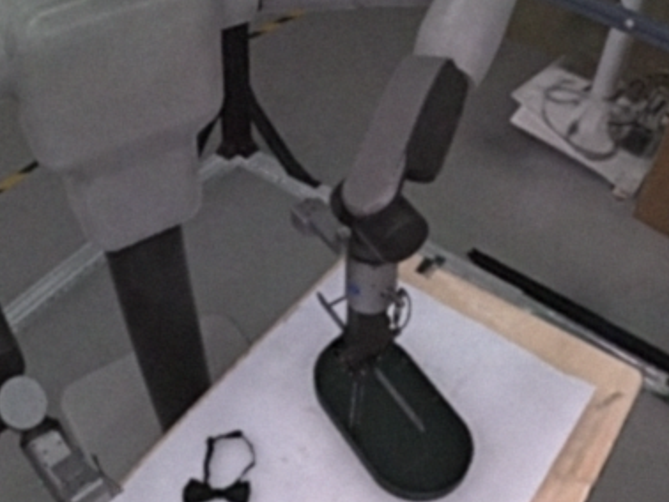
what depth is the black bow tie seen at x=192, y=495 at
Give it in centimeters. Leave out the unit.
95.4
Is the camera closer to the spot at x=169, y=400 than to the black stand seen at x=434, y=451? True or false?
false
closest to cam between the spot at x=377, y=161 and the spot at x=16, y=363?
spot at x=377, y=161
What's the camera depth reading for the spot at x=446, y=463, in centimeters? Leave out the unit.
96.8
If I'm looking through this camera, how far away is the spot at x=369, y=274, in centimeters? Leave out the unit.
72.3
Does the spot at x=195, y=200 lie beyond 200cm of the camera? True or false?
false
